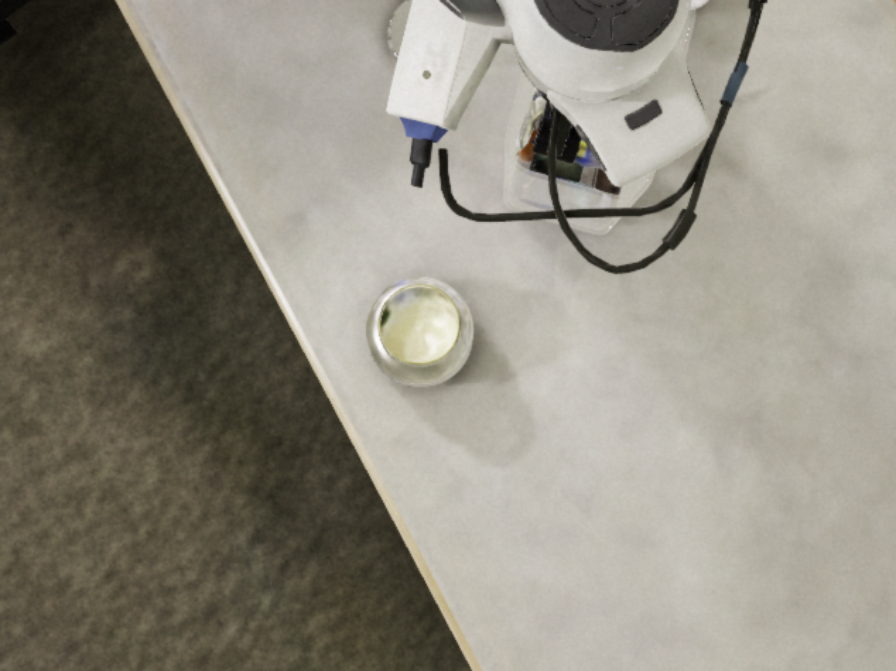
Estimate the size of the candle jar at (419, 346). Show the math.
Real size ≈ 8.1 cm
Opposite edges: (419, 276), (419, 386)
Apparent size = 386 − 276 = 110 px
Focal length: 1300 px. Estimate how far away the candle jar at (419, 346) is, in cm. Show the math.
Distance = focal length × real size ÷ apparent size = 1300 × 8.1 ÷ 110 = 95.7 cm
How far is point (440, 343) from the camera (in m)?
0.949
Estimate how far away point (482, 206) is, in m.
1.009
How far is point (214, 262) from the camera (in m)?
1.431
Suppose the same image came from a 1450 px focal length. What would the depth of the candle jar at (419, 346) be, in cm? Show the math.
Distance = focal length × real size ÷ apparent size = 1450 × 8.1 ÷ 110 = 106.8 cm
